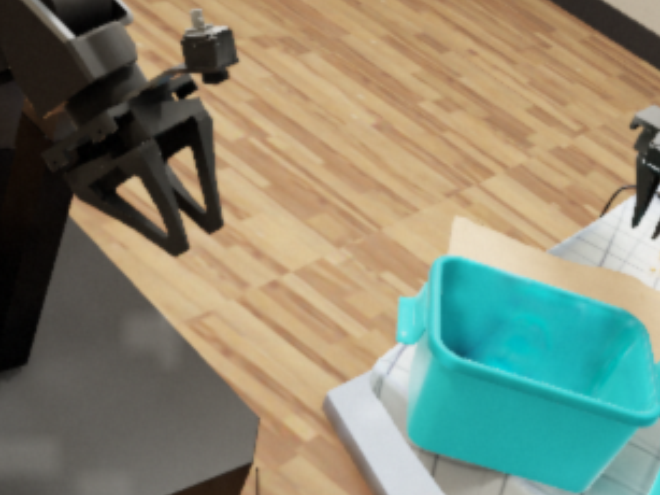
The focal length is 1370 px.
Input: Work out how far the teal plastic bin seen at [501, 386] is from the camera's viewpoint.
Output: about 1.00 m
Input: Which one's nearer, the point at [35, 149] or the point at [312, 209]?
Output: the point at [35, 149]
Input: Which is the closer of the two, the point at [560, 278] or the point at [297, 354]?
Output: the point at [560, 278]
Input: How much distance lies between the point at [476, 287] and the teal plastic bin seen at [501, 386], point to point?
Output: about 0.14 m
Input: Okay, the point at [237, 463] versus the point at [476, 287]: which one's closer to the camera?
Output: the point at [476, 287]
